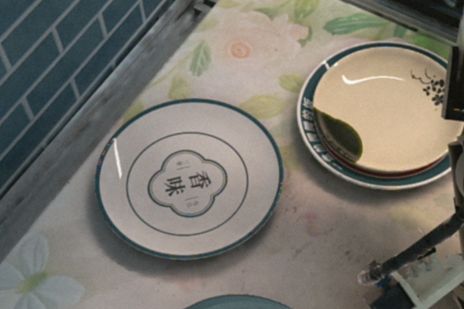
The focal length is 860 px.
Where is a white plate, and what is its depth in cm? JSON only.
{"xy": [158, 168], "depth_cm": 84.0}
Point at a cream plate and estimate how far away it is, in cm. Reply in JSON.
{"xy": [389, 121], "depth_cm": 86.2}
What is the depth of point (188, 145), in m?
0.853
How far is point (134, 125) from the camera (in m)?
0.850
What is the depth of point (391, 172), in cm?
83.6
